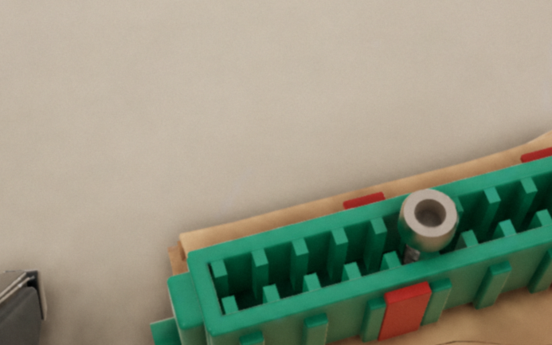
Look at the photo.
Q1. From the camera's viewpoint, is pixel (333,323) closer in than pixel (455,0)?
A1. yes

Q2. From the camera's viewpoint, is pixel (385,207) closer in than pixel (64,80)?
A2. yes

Q3. From the camera's viewpoint, is pixel (343,229) closer in than pixel (268,86)?
A3. yes

Q4. Range to pixel (475,326)? No need to be exact. Write numbers in words.
A4. ten centimetres

Q5. Judging from the image, how far is pixel (268,86) from pixel (475,326)? No need to be exact. Write numbers in words.
A5. four centimetres

Q6. So how far is pixel (64,80) from pixel (333,323)? No need to be exact. Write numbers in words.
A6. five centimetres

